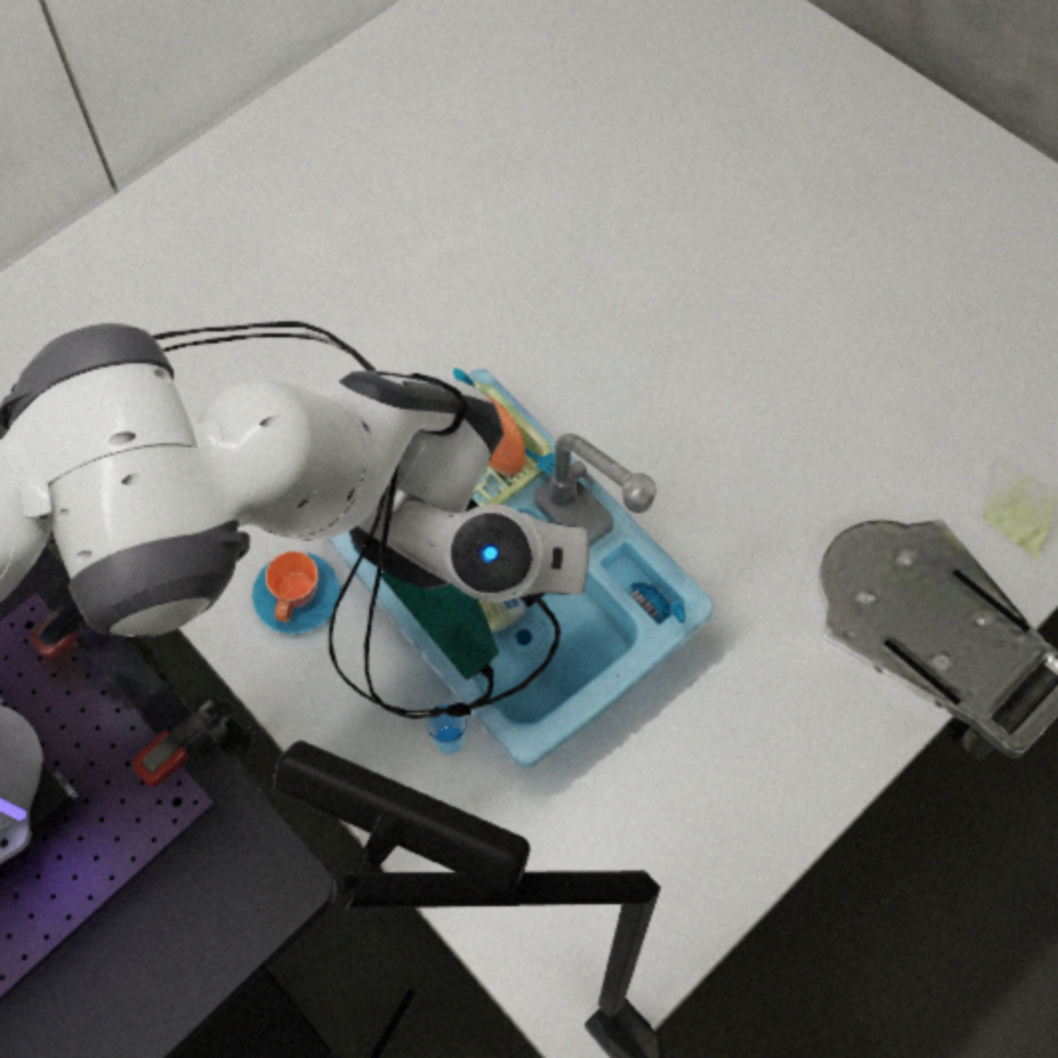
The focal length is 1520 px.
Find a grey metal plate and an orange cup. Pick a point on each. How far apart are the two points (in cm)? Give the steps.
Grey metal plate: at (887, 621), depth ≈ 161.5 cm
Orange cup: at (286, 585), depth ≈ 171.5 cm
Difference across the image ≈ 64.5 cm
Depth difference = 171.5 - 161.5 = 10.0 cm
Straight-line distance = sqrt(difference across the image^2 + depth difference^2) = sqrt(64.5^2 + 10.0^2) = 65.3 cm
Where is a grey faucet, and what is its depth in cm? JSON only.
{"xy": [553, 496], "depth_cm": 161.4}
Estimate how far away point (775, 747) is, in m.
1.572
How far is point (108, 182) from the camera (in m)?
2.058
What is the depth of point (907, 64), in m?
2.078
